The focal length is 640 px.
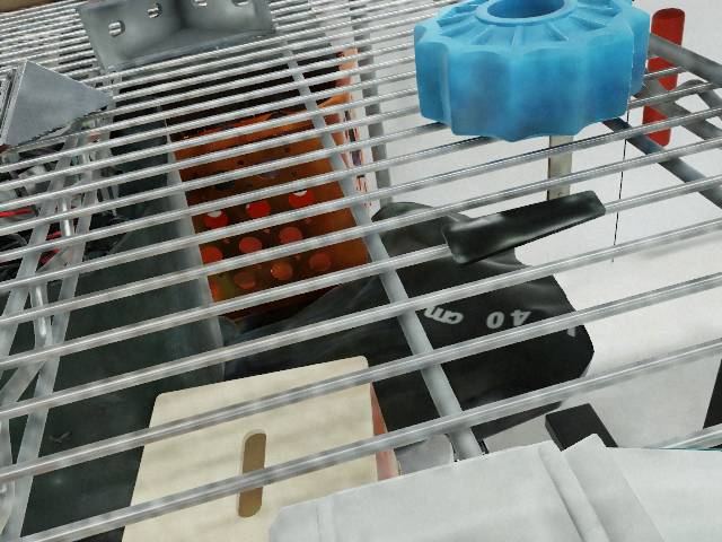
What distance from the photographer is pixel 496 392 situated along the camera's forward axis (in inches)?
21.75

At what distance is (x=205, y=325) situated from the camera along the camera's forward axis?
21.52 inches

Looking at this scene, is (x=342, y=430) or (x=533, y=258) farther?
(x=533, y=258)

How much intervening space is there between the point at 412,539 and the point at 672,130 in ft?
4.10

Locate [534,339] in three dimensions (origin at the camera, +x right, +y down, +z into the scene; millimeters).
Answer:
(153, 60, 564)

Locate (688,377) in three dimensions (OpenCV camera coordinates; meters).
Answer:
(0.514, 0.167, 1.002)

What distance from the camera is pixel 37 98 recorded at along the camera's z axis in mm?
280

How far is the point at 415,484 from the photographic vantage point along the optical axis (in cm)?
7.9

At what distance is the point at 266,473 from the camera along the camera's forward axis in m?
0.13

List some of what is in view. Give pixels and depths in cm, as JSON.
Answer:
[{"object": "blue scalloped wheel", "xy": [573, 46], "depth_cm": 20.1}, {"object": "black strip", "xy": [571, 209], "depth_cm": 18.7}]

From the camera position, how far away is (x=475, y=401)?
0.55m

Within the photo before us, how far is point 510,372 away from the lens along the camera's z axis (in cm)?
55.0

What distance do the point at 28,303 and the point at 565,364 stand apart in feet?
1.35

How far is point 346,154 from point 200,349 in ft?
0.84

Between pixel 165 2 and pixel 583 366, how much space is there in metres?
0.42

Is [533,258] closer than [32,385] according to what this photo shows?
No

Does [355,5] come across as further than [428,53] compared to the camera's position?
Yes

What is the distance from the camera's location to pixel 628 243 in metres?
0.17
